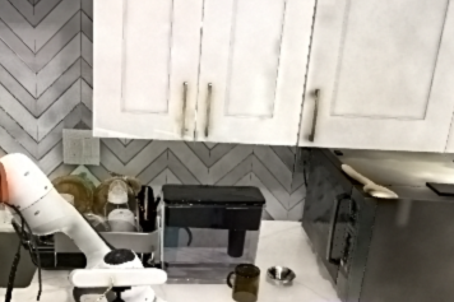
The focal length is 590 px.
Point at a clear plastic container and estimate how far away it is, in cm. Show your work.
Position in the image: (208, 255)
Opposite edges: (160, 236), (257, 249)
Size in pixels = √((257 - 160)² + (249 - 236)²) = 98 px
Real size ≈ 27.5 cm
Depth = focal length × real size / size in pixels = 590 × 27.5 / 98 = 165.6 cm
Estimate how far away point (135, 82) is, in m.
1.646
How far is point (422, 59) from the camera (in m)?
1.658
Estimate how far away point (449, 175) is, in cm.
169.5
